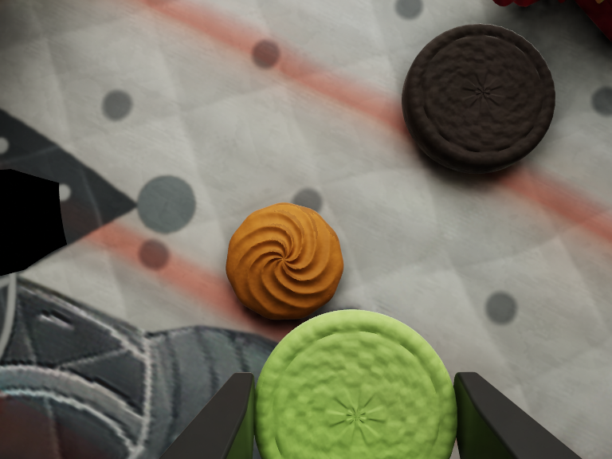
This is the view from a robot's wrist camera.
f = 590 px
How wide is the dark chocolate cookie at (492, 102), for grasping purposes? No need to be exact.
4 cm.
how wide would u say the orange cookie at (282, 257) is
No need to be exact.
3 cm.
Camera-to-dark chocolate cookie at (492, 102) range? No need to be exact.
17 cm.
